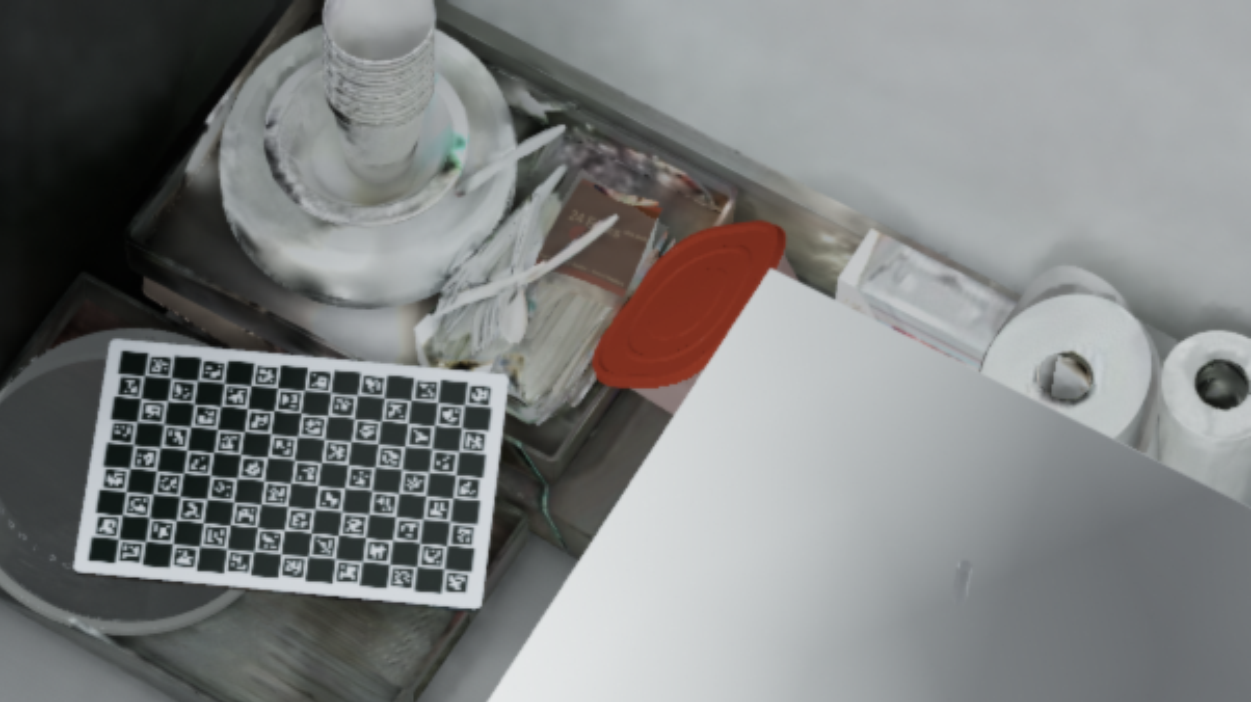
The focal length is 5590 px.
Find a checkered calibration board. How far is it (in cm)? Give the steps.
Location: (192, 424)
Edges: (91, 456), (494, 493)
Apparent size = sqrt((494 - 91)^2 + (493 - 456)^2) = 405 px
True size: about 30.0 cm
Depth = focal length * true size / apparent size = 5590 * 30.0 / 405 = 414.1 cm
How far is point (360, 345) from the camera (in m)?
4.261
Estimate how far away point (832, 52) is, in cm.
409.8
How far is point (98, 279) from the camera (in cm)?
429.5
